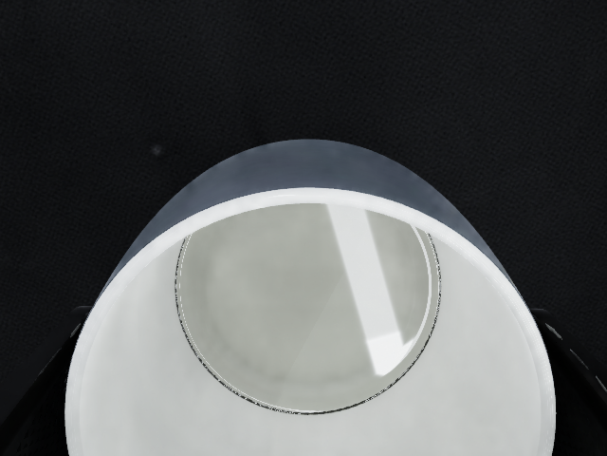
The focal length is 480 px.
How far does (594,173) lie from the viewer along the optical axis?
200mm

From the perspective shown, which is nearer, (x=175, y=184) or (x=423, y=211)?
(x=423, y=211)

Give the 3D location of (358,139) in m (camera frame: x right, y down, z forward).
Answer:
(0.023, -0.036, 0.198)

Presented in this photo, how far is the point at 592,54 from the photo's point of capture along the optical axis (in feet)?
0.628

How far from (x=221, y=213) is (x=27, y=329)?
18.9cm

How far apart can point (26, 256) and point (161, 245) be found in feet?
0.558

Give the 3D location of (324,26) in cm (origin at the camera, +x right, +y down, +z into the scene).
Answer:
(0.8, -7.9, 19.0)

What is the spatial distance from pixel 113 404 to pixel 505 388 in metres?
0.080

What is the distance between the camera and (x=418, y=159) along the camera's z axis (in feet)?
0.655

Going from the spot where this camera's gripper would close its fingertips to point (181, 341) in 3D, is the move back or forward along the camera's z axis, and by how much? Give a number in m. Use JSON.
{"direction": "forward", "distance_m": 0.039}

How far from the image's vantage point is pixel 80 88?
19.6 centimetres

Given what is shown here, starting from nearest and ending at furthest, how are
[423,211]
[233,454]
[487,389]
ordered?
[423,211]
[487,389]
[233,454]

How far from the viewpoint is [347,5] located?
189 mm

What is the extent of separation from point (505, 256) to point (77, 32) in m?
0.198

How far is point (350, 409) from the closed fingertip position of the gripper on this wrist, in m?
0.058

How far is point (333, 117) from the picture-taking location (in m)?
0.197

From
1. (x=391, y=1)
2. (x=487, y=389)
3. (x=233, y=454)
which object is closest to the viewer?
(x=487, y=389)

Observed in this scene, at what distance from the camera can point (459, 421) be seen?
0.117m

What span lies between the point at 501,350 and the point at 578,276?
0.130 meters

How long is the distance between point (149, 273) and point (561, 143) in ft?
0.554

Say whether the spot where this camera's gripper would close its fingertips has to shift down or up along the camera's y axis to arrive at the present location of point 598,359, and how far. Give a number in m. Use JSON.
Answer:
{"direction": "down", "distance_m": 0.034}

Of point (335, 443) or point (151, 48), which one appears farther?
point (151, 48)

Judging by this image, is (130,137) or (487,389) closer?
(487,389)

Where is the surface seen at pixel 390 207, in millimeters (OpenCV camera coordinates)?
(13, -3, 70)

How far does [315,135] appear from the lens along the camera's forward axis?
0.198 metres

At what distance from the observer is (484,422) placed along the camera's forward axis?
10.6 cm

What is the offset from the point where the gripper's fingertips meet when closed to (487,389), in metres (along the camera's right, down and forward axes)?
(0.041, 0.012, 0.000)
